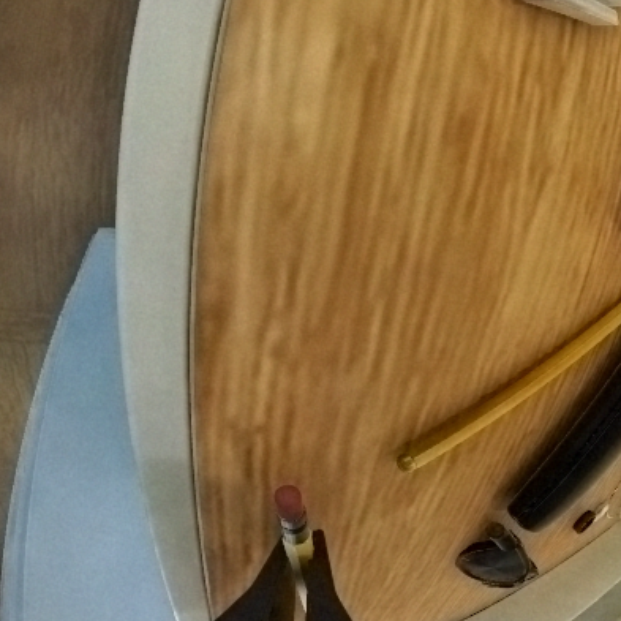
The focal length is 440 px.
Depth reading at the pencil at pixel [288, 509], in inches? 3.6 inches
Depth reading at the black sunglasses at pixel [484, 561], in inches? 8.3 inches
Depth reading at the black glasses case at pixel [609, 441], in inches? 6.3 inches
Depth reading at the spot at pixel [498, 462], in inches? 6.9 inches
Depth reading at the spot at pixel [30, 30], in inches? 21.4 inches
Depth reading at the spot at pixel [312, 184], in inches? 3.5 inches
